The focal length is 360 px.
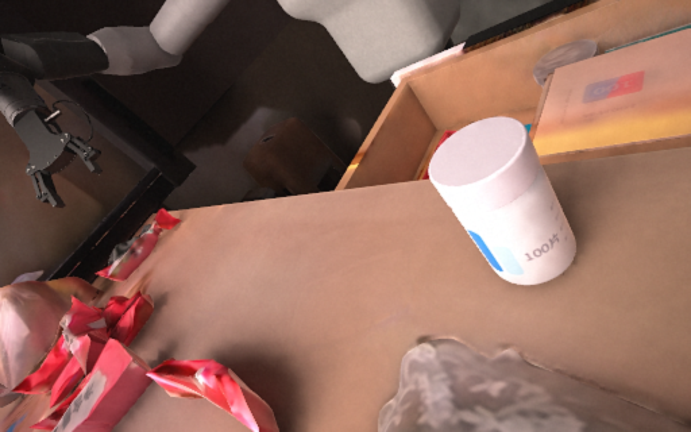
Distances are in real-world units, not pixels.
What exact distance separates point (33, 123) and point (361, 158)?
513 millimetres

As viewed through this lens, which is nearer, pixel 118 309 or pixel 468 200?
pixel 468 200

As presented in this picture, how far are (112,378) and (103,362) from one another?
1.17 inches

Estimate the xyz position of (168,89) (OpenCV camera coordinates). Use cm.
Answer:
(-78.1, -55.6, 159.2)

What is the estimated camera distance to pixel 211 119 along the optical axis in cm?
171.9

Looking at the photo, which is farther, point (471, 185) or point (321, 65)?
point (321, 65)

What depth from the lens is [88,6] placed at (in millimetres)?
1405

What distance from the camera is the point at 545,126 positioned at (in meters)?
0.33

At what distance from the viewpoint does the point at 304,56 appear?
2102mm

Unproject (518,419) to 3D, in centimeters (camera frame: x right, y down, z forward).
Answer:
(6.8, 8.0, 14.2)

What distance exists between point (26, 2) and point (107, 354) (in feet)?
5.09

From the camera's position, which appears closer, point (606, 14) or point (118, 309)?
point (606, 14)

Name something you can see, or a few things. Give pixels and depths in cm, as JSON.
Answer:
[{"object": "white bottle", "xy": [541, 243], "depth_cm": 17.4}, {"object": "red snack packet", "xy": [136, 319], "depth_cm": 48.0}]

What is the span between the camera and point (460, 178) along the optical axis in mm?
159

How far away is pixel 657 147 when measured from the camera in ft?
0.85

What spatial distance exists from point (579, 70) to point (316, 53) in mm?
2035

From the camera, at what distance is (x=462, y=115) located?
1.831 feet

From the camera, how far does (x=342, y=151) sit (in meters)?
2.28
